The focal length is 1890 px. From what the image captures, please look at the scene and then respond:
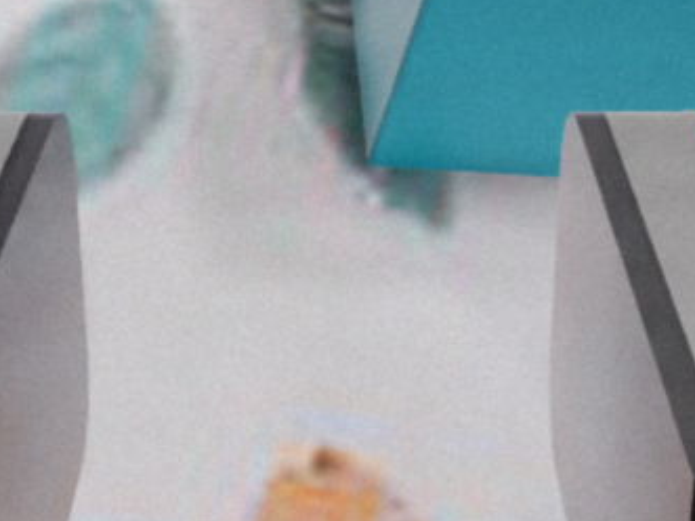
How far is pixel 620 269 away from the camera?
3.33 inches

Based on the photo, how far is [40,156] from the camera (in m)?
0.094

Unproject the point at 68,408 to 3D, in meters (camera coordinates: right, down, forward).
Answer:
(-0.015, 0.008, 0.103)

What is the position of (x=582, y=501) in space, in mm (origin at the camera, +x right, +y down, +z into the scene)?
(12, 12, 98)

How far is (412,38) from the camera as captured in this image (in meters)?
0.217

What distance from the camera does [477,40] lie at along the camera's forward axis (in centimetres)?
21.8

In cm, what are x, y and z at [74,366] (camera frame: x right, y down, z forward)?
(-1.5, 0.6, 10.5)

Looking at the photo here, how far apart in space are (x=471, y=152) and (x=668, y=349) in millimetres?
164

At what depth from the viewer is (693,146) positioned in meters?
0.095

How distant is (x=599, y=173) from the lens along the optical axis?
9.2 centimetres

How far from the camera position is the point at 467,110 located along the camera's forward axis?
23.1 centimetres

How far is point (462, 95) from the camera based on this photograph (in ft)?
0.748

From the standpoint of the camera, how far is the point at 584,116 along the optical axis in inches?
3.86
